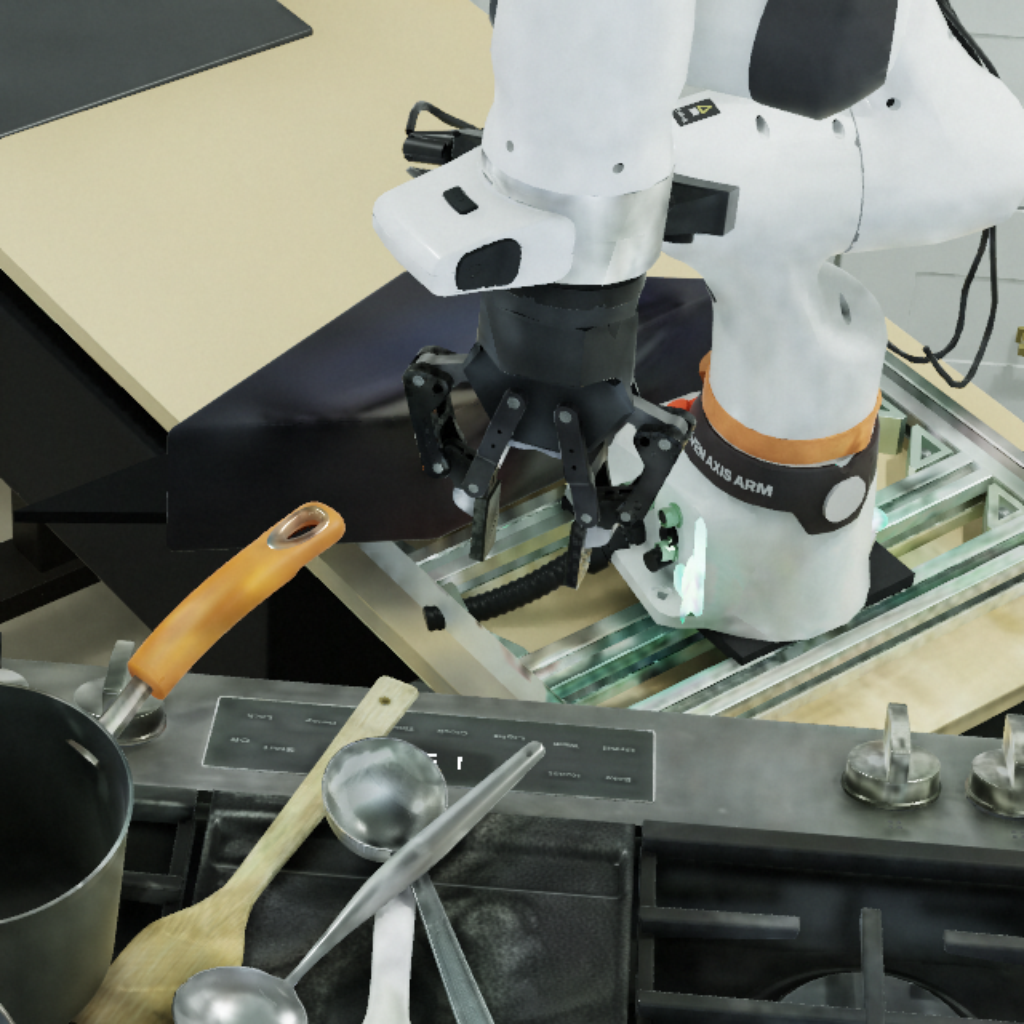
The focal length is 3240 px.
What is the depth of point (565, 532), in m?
2.249
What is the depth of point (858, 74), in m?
1.460
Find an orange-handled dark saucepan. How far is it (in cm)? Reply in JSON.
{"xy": [64, 815], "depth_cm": 168.1}
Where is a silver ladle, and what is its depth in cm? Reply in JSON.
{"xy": [269, 999], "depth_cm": 164.4}
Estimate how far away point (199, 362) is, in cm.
240.4
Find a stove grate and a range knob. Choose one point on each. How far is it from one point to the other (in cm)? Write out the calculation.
Stove grate: pixel (960, 863), depth ≈ 174.7 cm
Range knob: pixel (885, 780), depth ≈ 181.1 cm
Offset in the image plane ≈ 5.2 cm
Depth offset = 181.1 - 174.7 = 6.4 cm
Straight-line distance = sqrt(offset in the image plane^2 + depth offset^2) = sqrt(5.2^2 + 6.4^2) = 8.2 cm
